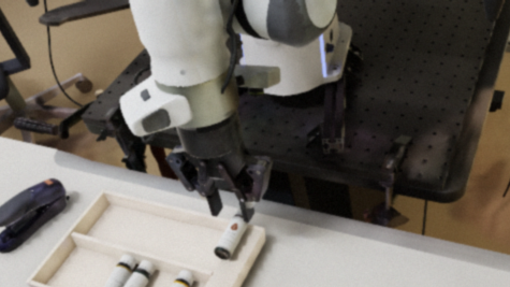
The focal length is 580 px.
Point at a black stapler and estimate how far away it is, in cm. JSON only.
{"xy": [40, 206], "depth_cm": 90.2}
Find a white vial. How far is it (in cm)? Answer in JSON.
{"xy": [223, 249], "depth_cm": 76.6}
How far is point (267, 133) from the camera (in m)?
0.94
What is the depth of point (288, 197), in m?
1.06
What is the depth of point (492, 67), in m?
1.02
